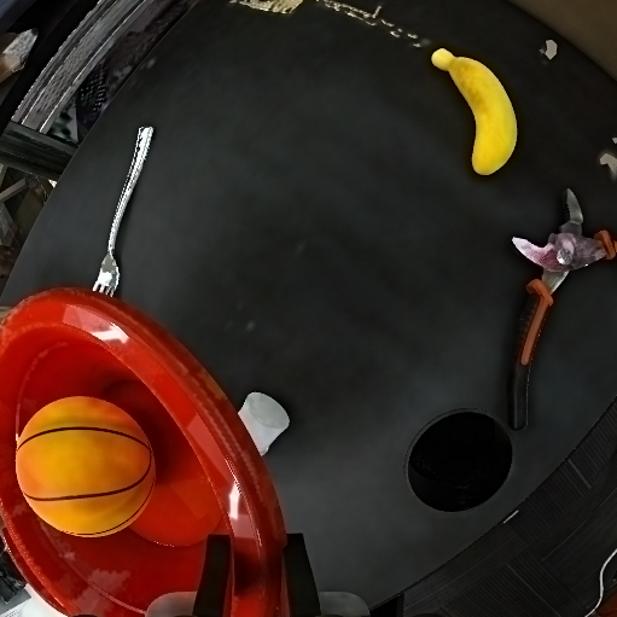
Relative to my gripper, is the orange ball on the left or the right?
Left
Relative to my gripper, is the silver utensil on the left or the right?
Left
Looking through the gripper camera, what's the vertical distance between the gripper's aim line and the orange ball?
Up by 0.9 inches
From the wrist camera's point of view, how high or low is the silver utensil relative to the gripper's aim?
Up by 8.8 inches
